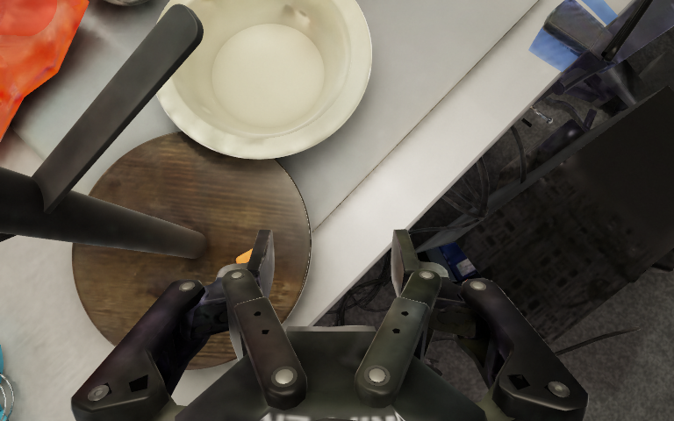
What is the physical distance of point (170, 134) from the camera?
0.302m

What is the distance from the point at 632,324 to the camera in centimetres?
102.5

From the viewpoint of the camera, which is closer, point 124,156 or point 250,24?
point 124,156

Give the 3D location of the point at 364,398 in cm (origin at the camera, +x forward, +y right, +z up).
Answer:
(10.8, 0.7, -5.0)

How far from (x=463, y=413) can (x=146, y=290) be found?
0.242m

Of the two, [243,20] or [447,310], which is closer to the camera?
[447,310]

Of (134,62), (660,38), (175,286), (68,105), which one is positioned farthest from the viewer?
(660,38)

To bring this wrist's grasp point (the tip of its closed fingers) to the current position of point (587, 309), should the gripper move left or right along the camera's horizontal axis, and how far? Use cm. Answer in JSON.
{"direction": "right", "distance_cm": 37.4}

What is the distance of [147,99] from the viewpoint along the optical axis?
0.371 feet

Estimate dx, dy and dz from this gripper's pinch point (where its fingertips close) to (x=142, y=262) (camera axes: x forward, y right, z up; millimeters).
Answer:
(78, -135, -21)

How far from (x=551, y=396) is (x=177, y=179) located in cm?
26.5

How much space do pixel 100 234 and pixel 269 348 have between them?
0.299 feet

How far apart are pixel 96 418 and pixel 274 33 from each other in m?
0.300

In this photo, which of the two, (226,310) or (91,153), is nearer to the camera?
(91,153)

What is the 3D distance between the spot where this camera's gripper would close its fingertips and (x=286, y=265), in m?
0.088

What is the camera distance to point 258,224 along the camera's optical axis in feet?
0.957

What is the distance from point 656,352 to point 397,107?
1105mm

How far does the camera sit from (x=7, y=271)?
308mm

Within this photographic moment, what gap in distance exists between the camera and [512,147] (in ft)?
3.604

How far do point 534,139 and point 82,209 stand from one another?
115.7cm

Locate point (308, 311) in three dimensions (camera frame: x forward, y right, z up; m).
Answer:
(0.304, -0.021, -0.075)

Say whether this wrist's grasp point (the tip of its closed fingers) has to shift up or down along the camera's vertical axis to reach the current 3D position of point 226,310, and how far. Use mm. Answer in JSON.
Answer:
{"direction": "down", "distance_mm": 22}

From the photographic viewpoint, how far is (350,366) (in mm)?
122

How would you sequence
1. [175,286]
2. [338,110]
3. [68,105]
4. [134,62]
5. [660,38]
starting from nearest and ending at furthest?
[134,62] → [175,286] → [338,110] → [68,105] → [660,38]

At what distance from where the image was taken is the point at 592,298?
611mm

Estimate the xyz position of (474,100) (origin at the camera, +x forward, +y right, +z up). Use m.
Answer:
(0.332, 0.111, 0.089)

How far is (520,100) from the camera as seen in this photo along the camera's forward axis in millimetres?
332
